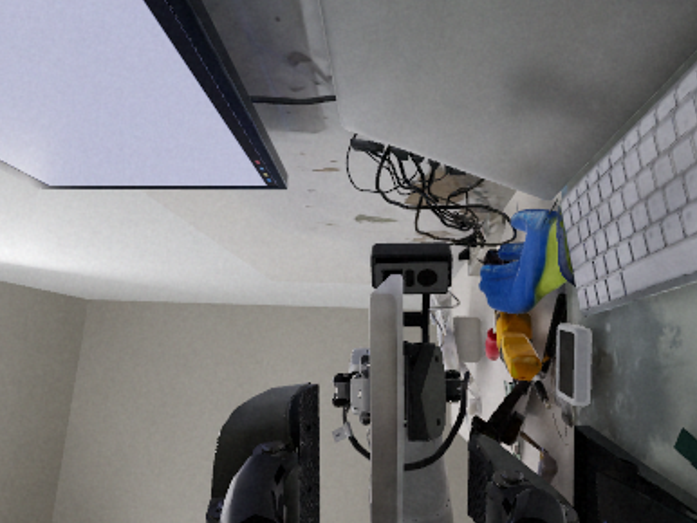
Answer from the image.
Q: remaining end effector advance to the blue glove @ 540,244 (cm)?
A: about 33.3 centimetres
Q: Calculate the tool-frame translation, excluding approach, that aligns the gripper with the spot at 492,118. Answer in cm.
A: 8.4 centimetres right / 19.2 centimetres up
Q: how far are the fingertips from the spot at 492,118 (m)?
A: about 0.321 metres
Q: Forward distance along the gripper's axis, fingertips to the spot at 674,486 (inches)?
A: about 4.6 inches
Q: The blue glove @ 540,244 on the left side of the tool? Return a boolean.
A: false
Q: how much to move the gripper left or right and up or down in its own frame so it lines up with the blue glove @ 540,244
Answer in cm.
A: 15.8 centimetres right / 8.4 centimetres up
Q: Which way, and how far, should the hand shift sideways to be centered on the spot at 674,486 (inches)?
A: 6.8 inches right
